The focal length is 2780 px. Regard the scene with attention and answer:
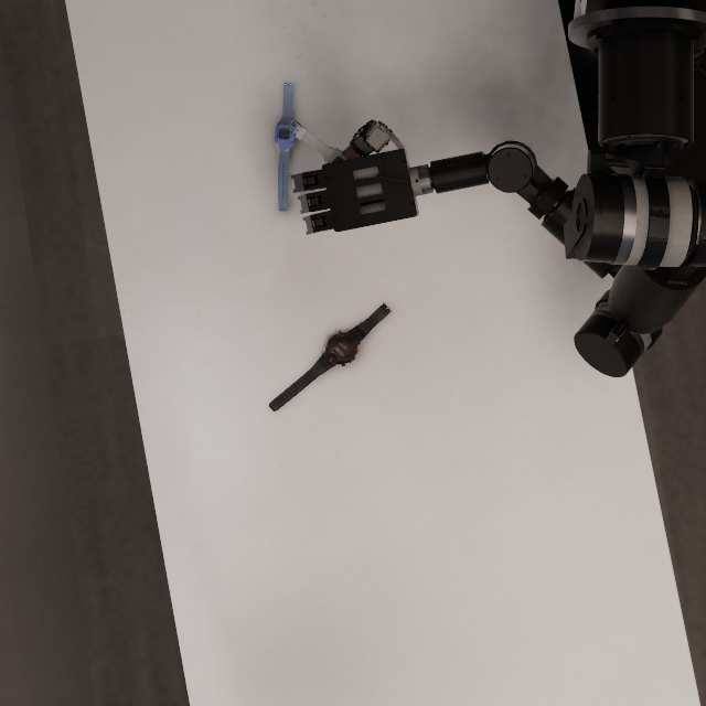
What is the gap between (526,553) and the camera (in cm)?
445.0

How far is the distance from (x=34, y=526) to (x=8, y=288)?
0.46 meters

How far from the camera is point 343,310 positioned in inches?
177.78

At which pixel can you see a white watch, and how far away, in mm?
(333,154), 4402 mm

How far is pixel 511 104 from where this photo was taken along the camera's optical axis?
4.54 meters

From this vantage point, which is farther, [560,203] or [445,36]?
[445,36]

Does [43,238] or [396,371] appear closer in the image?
[396,371]

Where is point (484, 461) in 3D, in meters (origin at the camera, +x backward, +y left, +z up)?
(-4.472, -0.212, -0.175)

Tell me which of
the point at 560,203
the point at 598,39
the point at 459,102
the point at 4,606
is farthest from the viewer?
the point at 4,606

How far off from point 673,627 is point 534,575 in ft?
0.77

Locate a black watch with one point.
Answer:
(343, 353)

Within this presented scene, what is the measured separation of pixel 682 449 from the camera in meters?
5.22

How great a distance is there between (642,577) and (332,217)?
2.516 feet

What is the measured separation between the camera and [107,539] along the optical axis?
525.3 cm

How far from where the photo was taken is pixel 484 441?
4.48 metres

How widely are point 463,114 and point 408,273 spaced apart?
278 mm

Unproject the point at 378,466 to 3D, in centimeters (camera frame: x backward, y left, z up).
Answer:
(-448.0, -4.2, -18.2)

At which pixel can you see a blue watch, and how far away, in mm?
(280, 135), 4546 mm

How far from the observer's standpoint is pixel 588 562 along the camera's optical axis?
14.578ft

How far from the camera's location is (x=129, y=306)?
14.876ft
